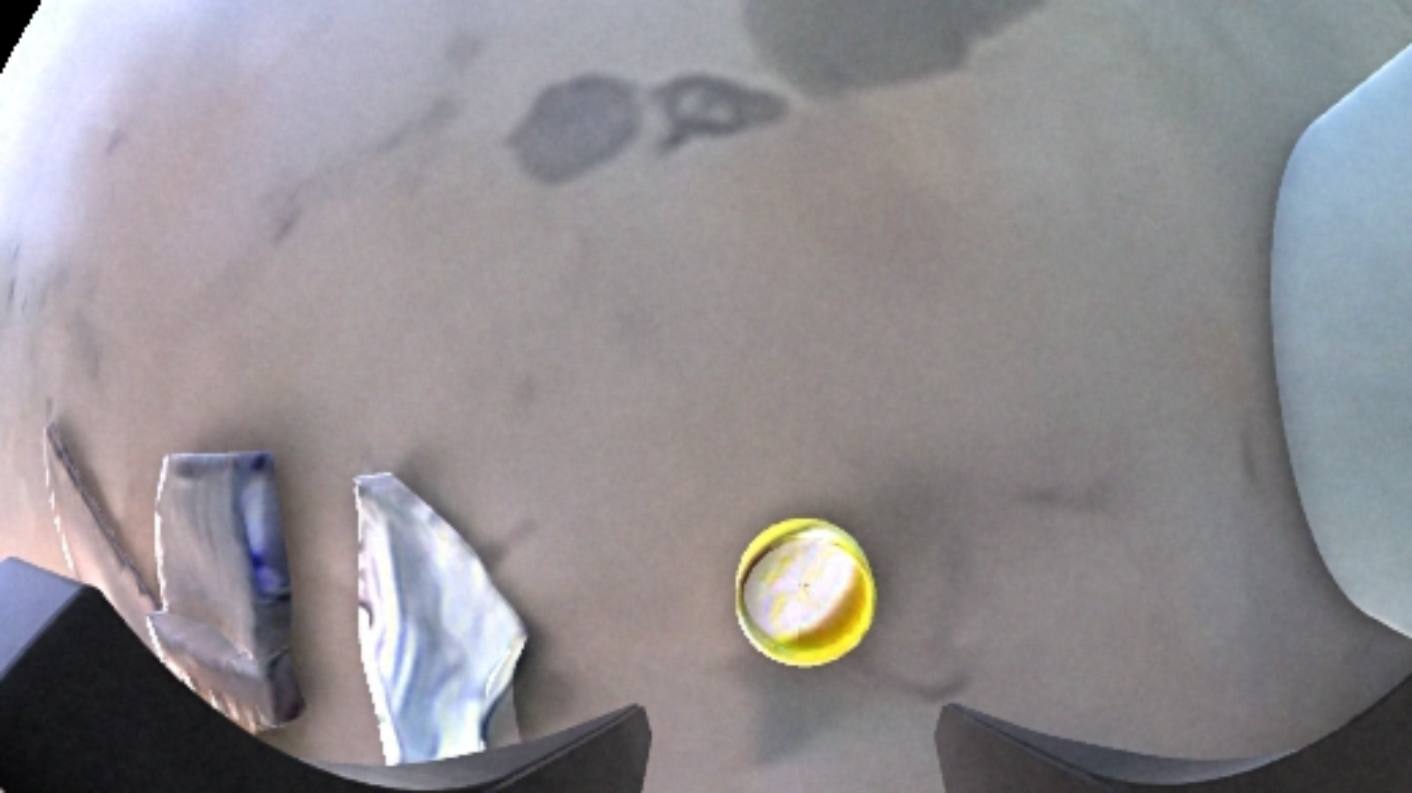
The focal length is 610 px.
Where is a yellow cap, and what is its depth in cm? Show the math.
Location: (810, 582)
Opposite edges: (806, 519), (806, 665)
Size in the image = 665 − 519 = 146 px
True size ≈ 4.0 cm
Distance from the camera = focal length × true size / size in the image = 610 × 4.0 / 146 = 16.7 cm
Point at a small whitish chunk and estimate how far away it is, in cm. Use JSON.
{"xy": [430, 683], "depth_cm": 16.7}
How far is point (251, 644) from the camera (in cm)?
16.1
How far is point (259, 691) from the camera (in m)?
0.16
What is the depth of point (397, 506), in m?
0.16
